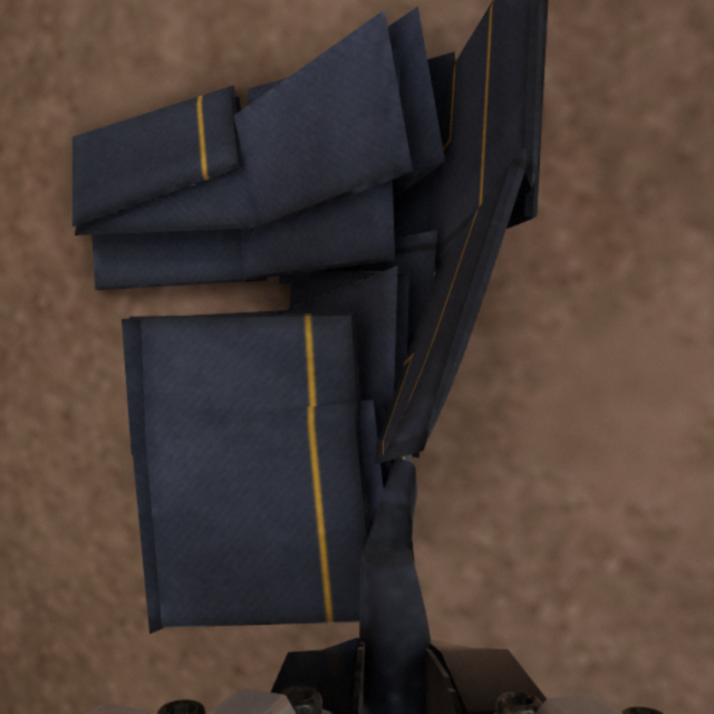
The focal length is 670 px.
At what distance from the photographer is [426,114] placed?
0.790 ft

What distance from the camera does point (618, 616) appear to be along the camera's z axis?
289 mm

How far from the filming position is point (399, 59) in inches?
9.60

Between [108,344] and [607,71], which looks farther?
[108,344]

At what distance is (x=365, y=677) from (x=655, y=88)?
0.254m

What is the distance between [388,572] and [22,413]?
286 mm

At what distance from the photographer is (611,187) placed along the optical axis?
0.913 feet

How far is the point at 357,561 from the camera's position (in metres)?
0.230

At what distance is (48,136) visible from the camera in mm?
338

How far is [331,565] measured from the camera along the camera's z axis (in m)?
0.231

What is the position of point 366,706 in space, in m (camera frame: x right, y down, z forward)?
(0.002, 0.068, 0.129)

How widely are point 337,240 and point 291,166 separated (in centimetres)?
3.8

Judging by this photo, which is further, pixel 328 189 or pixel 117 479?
pixel 117 479

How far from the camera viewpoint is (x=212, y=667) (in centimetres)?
33.5

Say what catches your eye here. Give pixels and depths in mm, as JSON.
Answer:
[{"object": "denim trousers", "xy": [252, 427], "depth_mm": 237}]

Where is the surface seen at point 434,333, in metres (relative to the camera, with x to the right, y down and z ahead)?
(0.022, -0.007, 0.190)

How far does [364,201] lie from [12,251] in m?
0.206
